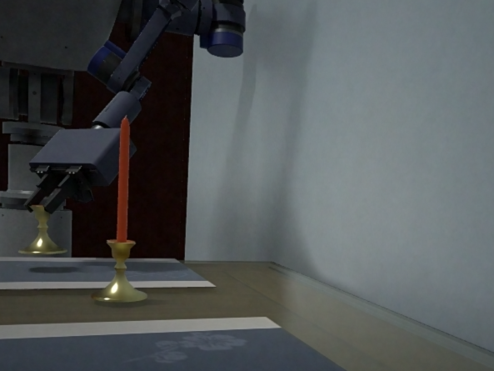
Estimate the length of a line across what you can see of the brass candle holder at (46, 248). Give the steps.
True size ≈ 7.2 cm
Edge pixels: (42, 206), (42, 254)
Size in the image = 254 - 206 = 48 px
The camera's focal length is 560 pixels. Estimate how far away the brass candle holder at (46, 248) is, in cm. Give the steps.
Depth = focal length · true size / size in the image = 560 · 7.2 / 48 = 84.0 cm
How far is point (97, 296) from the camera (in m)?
0.669
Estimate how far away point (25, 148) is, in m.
1.192
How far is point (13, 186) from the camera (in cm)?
120.4
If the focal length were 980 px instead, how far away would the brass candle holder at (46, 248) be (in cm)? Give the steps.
Depth = focal length · true size / size in the image = 980 · 7.2 / 48 = 147.0 cm
